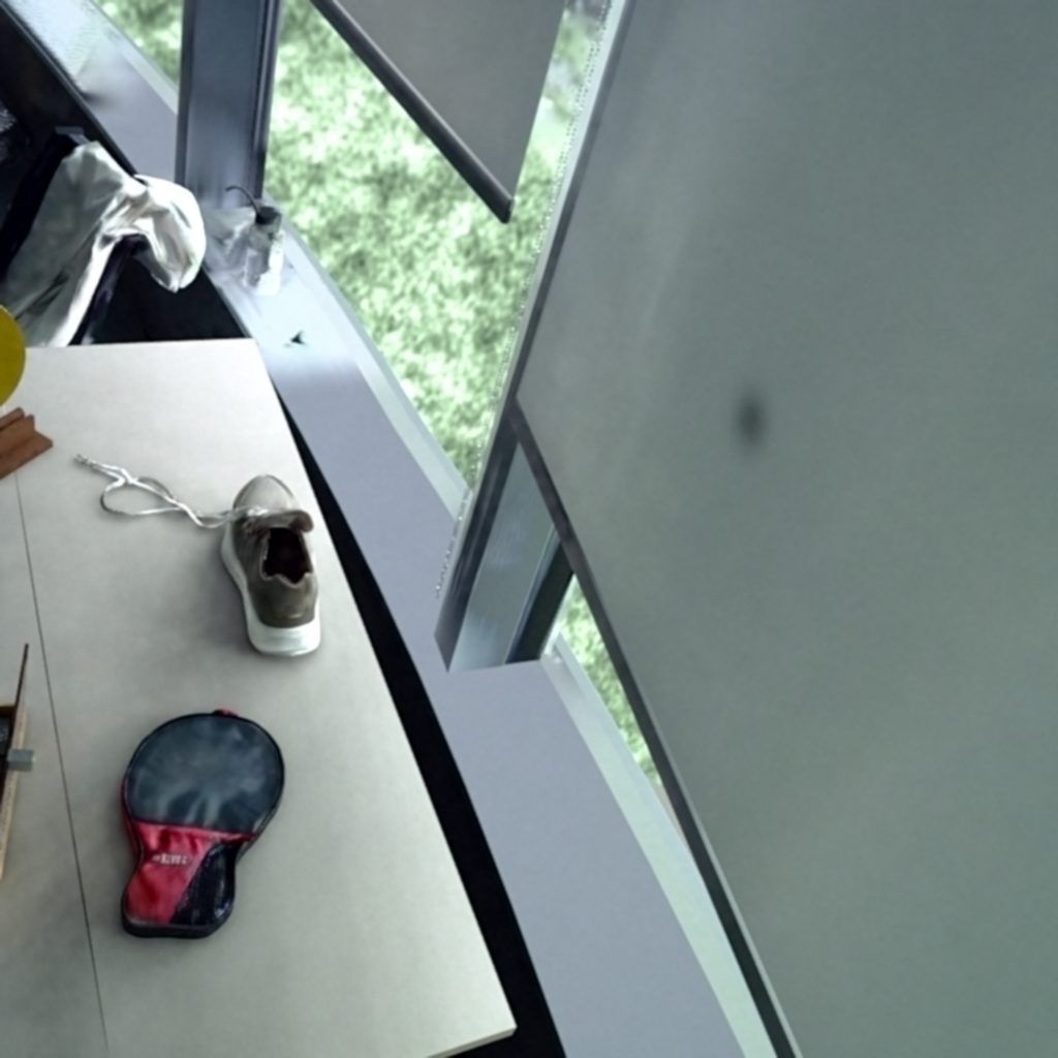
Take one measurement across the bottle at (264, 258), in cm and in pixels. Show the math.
Physical size ~ 22.1 cm
Edges: (253, 199), (272, 294)
Size in the image = sqrt((272 - 253)**2 + (294 - 199)**2) = 97 px
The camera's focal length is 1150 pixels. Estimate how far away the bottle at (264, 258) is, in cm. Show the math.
Distance from the camera = focal length * physical size / size in the image = 1150 * 22.1 / 97 = 262.0 cm
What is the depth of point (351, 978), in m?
1.18
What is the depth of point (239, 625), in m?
1.47
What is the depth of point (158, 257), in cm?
197.2
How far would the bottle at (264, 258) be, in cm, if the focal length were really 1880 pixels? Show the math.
Distance from the camera = focal length * physical size / size in the image = 1880 * 22.1 / 97 = 428.3 cm
